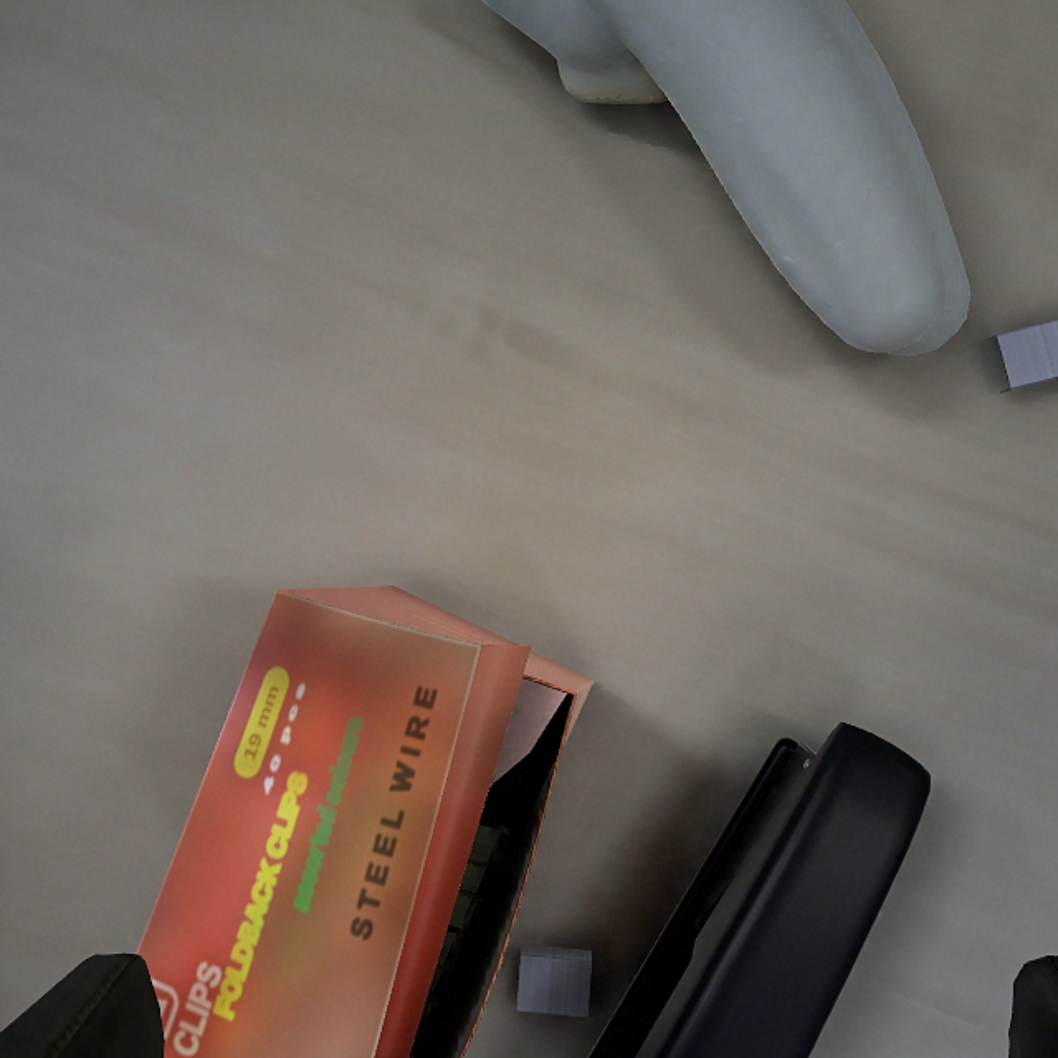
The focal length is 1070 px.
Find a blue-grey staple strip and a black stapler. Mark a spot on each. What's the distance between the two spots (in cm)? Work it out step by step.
Blue-grey staple strip: at (1017, 346), depth ~ 23.9 cm
Black stapler: at (822, 857), depth ~ 20.7 cm
Gap in the image plane ~ 11.6 cm
Depth gap = 23.9 - 20.7 = 3.2 cm
Distance = sqrt(gap in the image plane**2 + depth gap**2) = sqrt(11.6**2 + 3.2**2) = 12.0 cm
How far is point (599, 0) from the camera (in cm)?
21.3
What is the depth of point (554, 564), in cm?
24.9
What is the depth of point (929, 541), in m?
0.245
